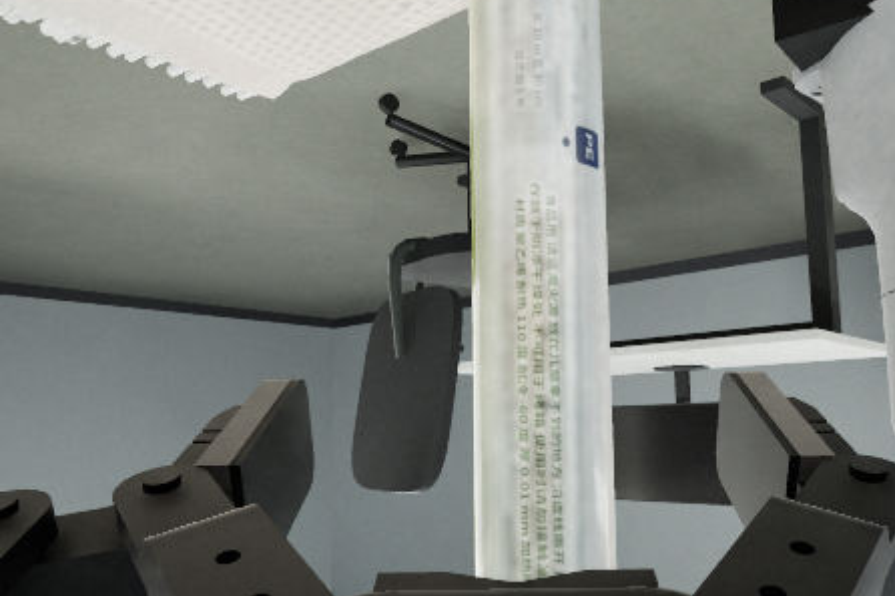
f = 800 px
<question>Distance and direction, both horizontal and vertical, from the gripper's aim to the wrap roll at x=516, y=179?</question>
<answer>1 mm right / 36 mm up</answer>
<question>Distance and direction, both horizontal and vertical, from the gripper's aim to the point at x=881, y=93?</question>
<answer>184 mm right / 54 mm up</answer>
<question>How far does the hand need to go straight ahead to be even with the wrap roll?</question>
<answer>72 mm</answer>
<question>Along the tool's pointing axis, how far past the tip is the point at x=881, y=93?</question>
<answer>271 mm</answer>
